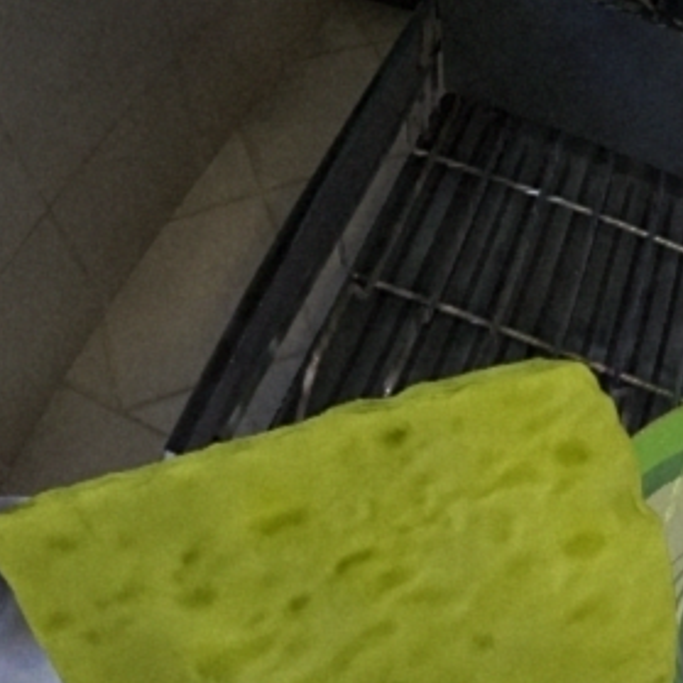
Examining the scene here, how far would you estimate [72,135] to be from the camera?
29.3cm

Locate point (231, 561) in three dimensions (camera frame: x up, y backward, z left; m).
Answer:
(-0.022, -0.068, 0.011)

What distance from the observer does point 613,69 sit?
301 millimetres

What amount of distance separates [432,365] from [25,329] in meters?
0.197

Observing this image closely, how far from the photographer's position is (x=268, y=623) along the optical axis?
0.224ft

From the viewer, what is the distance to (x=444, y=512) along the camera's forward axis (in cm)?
6.7

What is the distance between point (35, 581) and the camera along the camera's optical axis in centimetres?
7.0

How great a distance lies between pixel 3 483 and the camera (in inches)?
13.40

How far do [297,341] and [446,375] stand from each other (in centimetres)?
8.7

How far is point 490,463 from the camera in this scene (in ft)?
0.219

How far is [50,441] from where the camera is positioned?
1.150 ft

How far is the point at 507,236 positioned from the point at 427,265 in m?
0.048

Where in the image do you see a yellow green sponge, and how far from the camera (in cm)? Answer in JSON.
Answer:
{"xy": [329, 674], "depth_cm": 6.8}

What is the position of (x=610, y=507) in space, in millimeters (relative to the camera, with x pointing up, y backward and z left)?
(-17, -66, -27)

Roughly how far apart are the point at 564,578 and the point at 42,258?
300 mm
